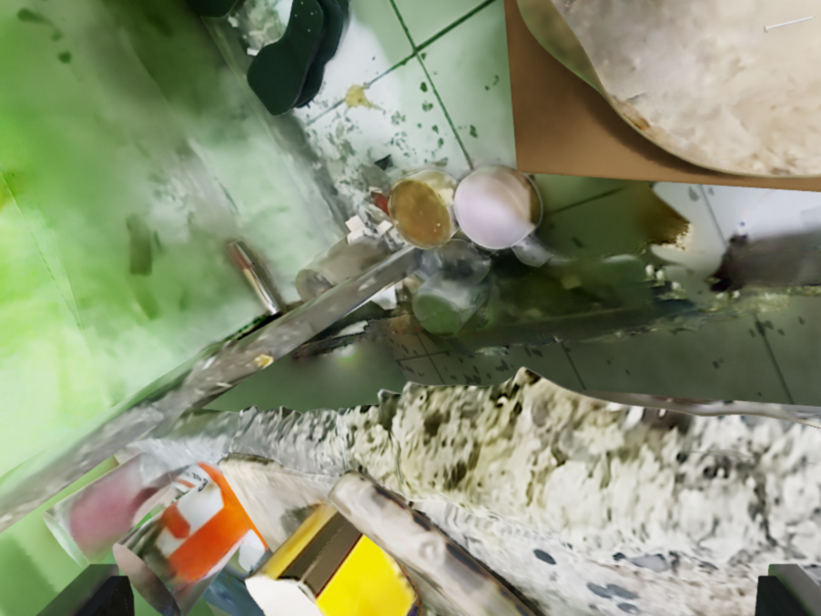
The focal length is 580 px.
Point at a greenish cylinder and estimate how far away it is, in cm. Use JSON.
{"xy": [438, 295], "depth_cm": 89.3}
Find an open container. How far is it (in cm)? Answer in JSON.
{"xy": [325, 610], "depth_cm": 32.9}
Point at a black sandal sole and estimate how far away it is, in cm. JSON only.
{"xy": [278, 76], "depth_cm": 96.8}
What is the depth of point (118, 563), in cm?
49.0
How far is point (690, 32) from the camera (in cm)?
25.4
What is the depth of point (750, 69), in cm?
24.9
